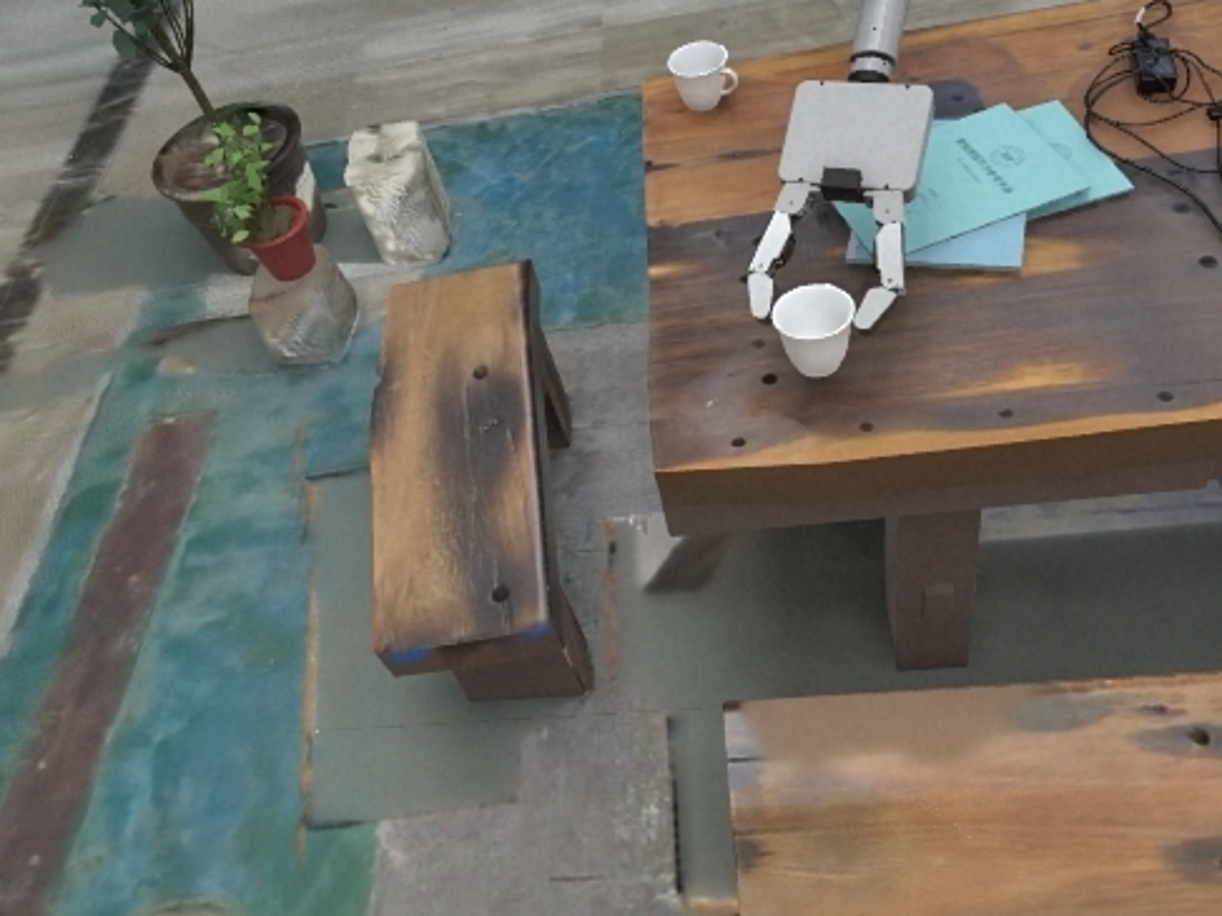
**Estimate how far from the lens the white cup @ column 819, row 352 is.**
about 4 feet

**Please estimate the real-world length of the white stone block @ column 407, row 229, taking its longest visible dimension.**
about 1 foot

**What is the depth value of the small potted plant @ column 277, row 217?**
about 8 feet

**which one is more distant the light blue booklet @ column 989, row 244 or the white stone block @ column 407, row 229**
the white stone block

